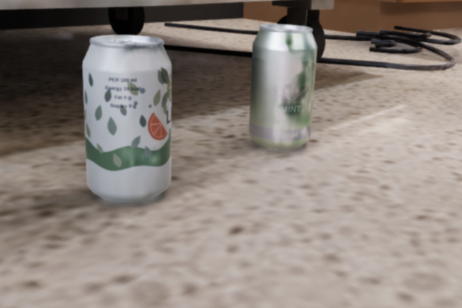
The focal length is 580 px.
Teleop here, how wide is the green can at (284, 68) so I can set the jaws, in mm? Answer in JSON.
Answer:
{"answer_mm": 64}
What's the overall length of the green can at (284, 68), in mm? Answer in JSON.
Answer:
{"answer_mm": 133}
What gripper opening do I need for the white soda can at (136, 175), in mm? Answer in JSON.
Answer:
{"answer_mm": 64}
how long the white soda can at (136, 175) in real life
Use mm. Answer in JSON.
Answer:
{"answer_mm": 129}
